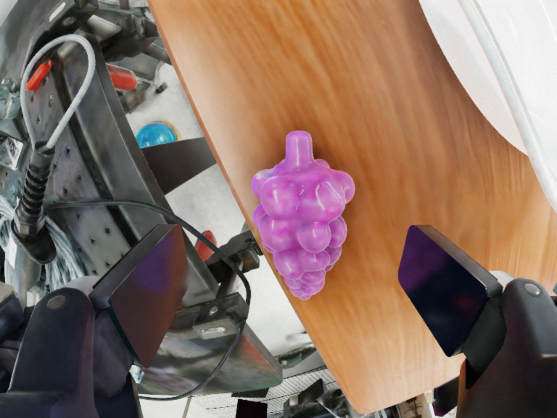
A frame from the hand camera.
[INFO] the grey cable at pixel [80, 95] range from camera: 4.3 inches.
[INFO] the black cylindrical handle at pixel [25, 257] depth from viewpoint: 4.9 inches.
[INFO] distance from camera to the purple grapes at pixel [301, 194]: 3.1 inches.
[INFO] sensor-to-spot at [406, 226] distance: 4.9 inches.
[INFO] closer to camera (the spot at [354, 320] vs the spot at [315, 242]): The spot at [315, 242].
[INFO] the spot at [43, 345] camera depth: 0.7 inches.
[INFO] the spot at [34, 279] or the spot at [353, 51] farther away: The spot at [34, 279].
